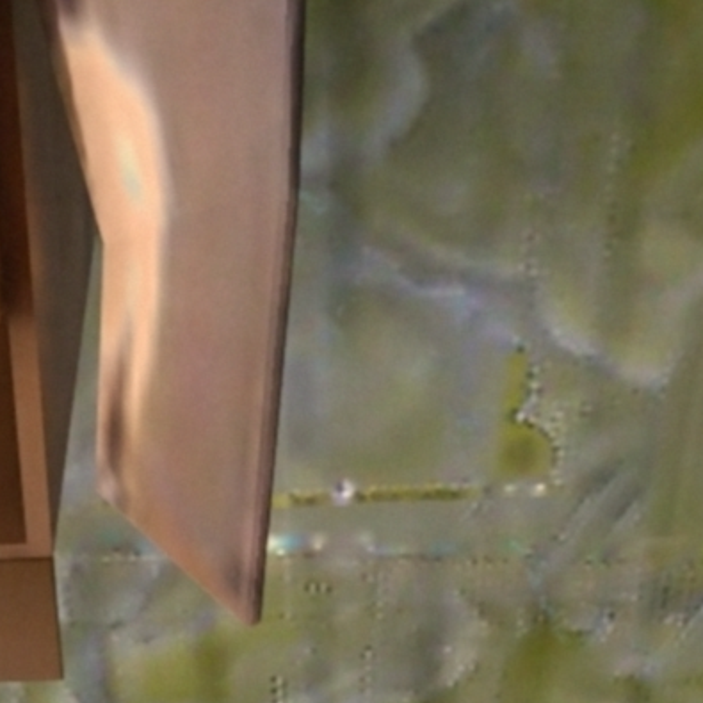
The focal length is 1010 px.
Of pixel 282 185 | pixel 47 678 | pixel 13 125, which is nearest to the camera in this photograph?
pixel 282 185

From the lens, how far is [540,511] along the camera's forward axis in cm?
34.6

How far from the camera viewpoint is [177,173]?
0.12 metres

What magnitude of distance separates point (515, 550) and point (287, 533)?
79mm

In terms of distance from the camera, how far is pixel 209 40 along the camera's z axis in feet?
0.34

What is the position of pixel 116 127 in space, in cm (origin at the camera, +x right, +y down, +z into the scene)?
(-3.0, -2.8, 12.7)

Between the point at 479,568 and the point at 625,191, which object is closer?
the point at 625,191

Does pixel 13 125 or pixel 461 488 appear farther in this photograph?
pixel 461 488

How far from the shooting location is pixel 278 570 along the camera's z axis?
34.5 cm

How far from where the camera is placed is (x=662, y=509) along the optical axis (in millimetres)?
350

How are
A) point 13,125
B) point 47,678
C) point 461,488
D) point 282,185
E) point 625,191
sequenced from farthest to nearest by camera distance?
point 461,488 > point 625,191 > point 47,678 > point 13,125 > point 282,185

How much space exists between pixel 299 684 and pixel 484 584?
7.7 cm

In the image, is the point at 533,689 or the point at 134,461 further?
the point at 533,689

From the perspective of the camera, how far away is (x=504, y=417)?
1.080 feet

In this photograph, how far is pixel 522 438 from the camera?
0.33m

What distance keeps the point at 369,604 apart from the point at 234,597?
237 millimetres

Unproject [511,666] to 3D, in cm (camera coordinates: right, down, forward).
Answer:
(5.8, 11.5, 37.3)

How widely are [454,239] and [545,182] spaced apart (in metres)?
0.03

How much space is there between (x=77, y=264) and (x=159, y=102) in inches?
4.19

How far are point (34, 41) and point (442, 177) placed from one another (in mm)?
160

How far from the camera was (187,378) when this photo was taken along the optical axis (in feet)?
0.42

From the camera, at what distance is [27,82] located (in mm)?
145

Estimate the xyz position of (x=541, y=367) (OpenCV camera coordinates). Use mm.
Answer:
(59, 5, 323)
